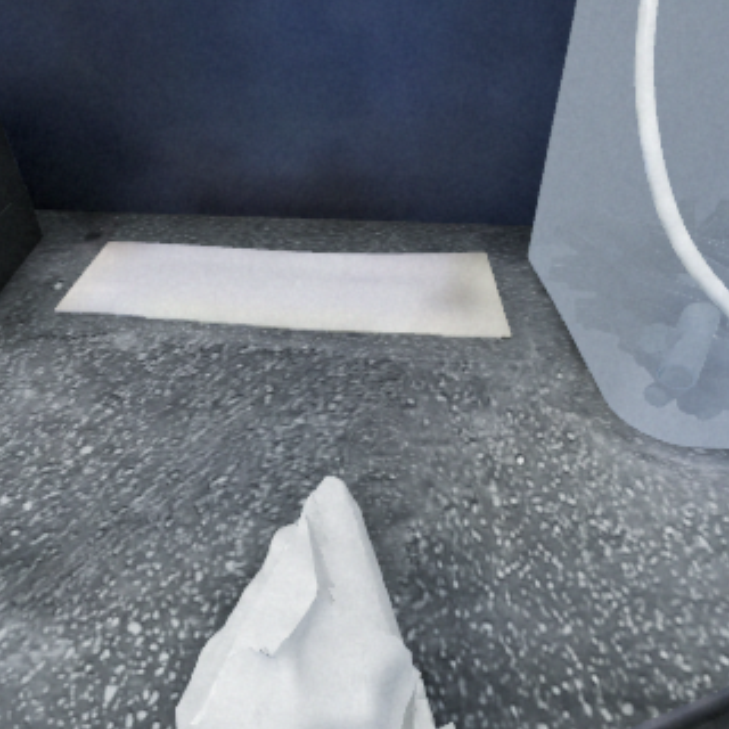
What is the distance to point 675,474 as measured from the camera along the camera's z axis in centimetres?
24.5

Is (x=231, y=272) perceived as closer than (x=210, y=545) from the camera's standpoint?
No

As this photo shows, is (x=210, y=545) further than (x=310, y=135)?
No

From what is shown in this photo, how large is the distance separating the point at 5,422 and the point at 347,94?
290 mm

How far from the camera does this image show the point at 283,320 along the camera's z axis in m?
0.309

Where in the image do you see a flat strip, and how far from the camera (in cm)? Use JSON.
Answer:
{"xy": [315, 301], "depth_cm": 32.5}

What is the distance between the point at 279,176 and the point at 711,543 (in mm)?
337

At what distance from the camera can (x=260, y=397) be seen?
10.32 inches

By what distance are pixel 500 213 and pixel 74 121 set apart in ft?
1.060

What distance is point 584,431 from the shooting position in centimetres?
26.1

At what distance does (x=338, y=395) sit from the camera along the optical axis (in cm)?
26.7

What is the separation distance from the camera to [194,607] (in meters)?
0.182

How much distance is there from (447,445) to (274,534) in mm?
88

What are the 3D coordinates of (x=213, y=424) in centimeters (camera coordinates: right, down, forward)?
(-7.4, 2.8, 24.6)

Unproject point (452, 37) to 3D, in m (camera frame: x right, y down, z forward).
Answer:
(0.051, -0.207, 0.341)

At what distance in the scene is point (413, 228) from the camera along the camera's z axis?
1.353 feet

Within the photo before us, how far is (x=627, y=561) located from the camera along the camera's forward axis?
211 mm
